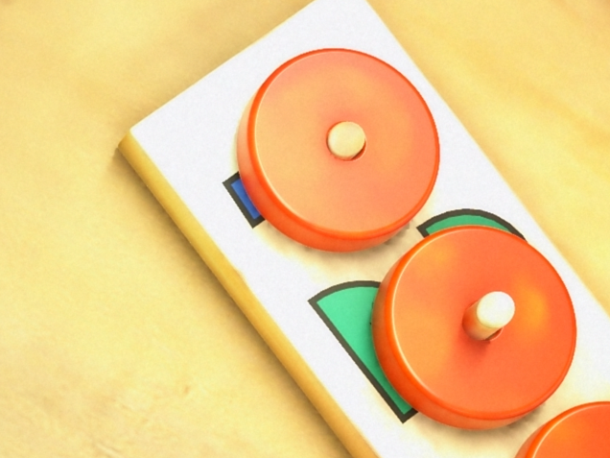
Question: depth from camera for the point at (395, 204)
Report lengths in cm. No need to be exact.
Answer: Around 71 cm

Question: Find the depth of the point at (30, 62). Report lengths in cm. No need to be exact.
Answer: Around 72 cm

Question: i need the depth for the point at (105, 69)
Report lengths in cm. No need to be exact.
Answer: Around 72 cm

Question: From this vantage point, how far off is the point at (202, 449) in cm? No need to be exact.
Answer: Around 70 cm

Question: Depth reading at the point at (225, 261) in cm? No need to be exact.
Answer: Around 71 cm

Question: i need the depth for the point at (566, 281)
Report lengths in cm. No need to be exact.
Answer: Around 72 cm

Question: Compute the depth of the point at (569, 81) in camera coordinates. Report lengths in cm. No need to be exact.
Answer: Around 75 cm

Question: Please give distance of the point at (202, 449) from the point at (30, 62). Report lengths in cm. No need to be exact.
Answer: Around 8 cm

